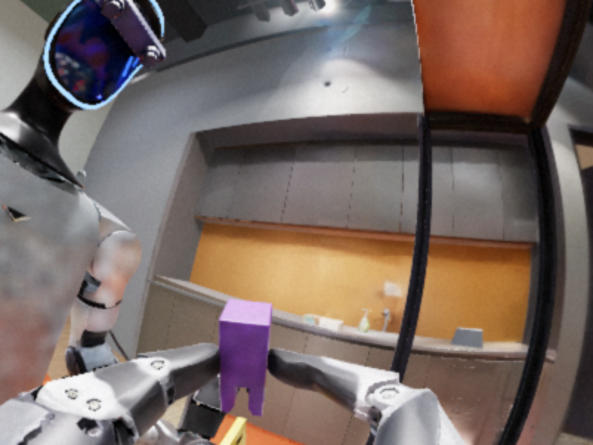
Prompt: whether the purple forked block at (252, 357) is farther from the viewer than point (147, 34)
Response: no

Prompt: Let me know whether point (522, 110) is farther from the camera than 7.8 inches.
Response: yes

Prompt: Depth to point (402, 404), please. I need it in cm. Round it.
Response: 4

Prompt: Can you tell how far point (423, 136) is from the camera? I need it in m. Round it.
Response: 0.56

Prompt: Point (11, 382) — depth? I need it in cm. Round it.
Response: 12

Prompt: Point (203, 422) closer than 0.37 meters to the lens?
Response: yes

